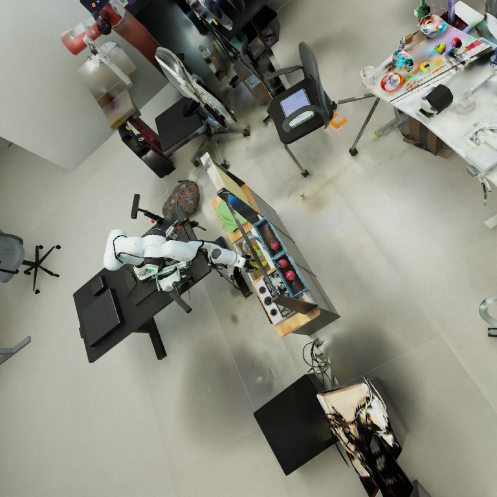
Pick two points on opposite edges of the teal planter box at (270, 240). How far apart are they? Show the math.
Actual size ≈ 24.2 cm
Edges: (259, 220), (278, 254)
Apparent size = √((278 - 259)² + (254 - 220)²) = 39 px
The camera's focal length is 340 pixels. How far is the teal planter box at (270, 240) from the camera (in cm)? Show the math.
Depth = focal length × actual size / apparent size = 340 × 24.2 / 39 = 211.0 cm
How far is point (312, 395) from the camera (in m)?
2.232
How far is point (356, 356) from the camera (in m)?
2.348
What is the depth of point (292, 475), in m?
2.338
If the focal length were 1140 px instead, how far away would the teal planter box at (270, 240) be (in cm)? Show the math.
Depth = focal length × actual size / apparent size = 1140 × 24.2 / 39 = 707.4 cm
